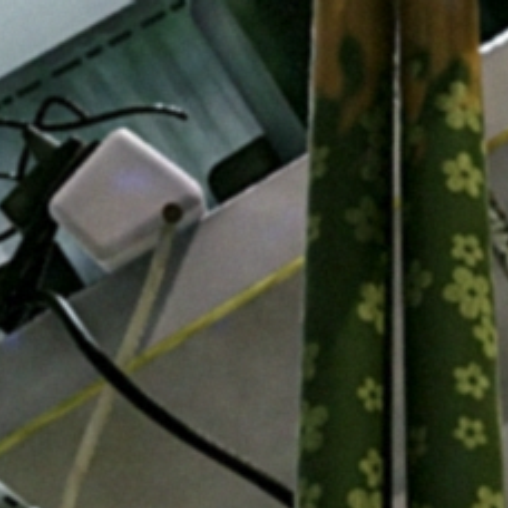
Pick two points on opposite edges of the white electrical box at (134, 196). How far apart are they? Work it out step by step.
Actual span ≈ 5.5 cm
Opposite edges: (82, 249), (169, 162)
Span in the image = sqrt((169 - 82)^2 + (249 - 162)^2) = 123 px
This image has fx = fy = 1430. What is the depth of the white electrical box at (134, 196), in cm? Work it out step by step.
Distance = focal length * actual span / span in the image = 1430 * 5.5 / 123 = 63.9 cm
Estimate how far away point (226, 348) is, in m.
0.72
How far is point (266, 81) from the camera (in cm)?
79.2
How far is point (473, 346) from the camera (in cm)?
11.5
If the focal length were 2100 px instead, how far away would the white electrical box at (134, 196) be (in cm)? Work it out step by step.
Distance = focal length * actual span / span in the image = 2100 * 5.5 / 123 = 93.9 cm
